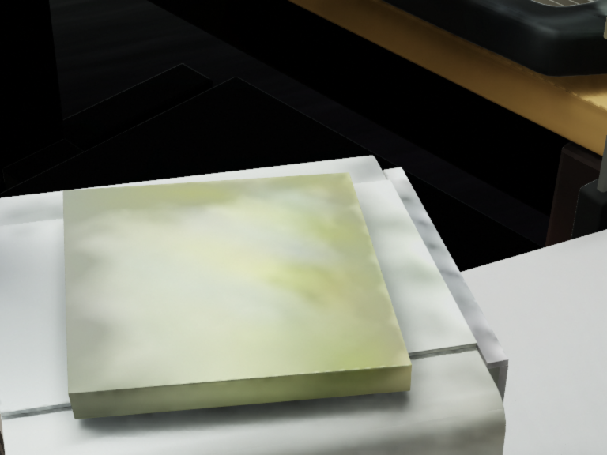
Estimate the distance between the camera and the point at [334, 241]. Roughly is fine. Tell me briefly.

Close to 0.3m.

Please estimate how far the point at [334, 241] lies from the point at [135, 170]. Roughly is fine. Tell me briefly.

1.2m or so.

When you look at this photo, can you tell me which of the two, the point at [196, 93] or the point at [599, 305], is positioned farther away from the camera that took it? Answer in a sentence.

The point at [196, 93] sits farther back.

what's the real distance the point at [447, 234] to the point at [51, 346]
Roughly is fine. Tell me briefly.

Looks like 1.2m.

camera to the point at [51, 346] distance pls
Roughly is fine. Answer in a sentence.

It's 0.3m away.

